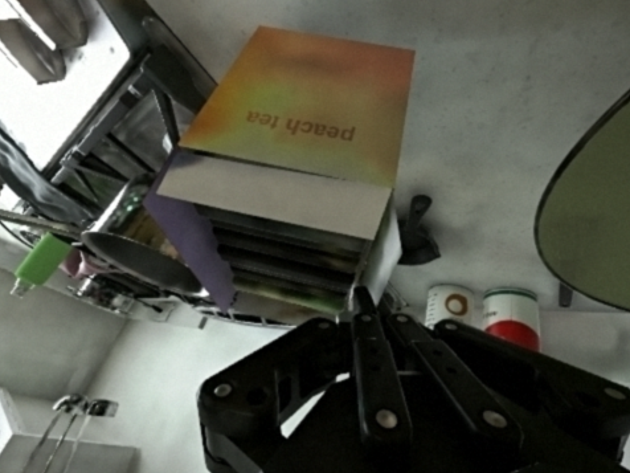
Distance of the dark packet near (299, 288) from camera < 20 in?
Yes
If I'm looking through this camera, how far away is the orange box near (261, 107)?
5.4 in
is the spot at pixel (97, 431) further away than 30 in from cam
Yes
